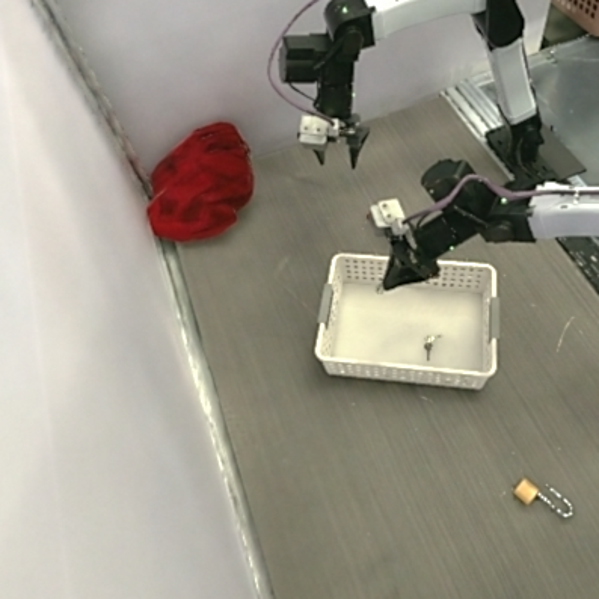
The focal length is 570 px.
<question>Tell me which of the white plastic basket at pixel (397, 344) and the red cloth at pixel (187, 211) sits nearer to the lens.</question>
<answer>The nearer one is the white plastic basket.</answer>
<question>From where this photo was taken, how far away is pixel (441, 144) in cm?</question>
<answer>About 125.6 cm.</answer>
<question>In this picture, how far from the camera is pixel (130, 107) in cm?</question>
<answer>The depth is 113.6 cm.</answer>
<question>how far is pixel (80, 314) from the white plastic basket at pixel (397, 344) in real life
I need it in cm.</question>
<answer>Estimated: 59.9 cm.</answer>
<question>Which of pixel (438, 71) and pixel (482, 509) is at the greater distance from the camera?</question>
<answer>That would be pixel (438, 71).</answer>
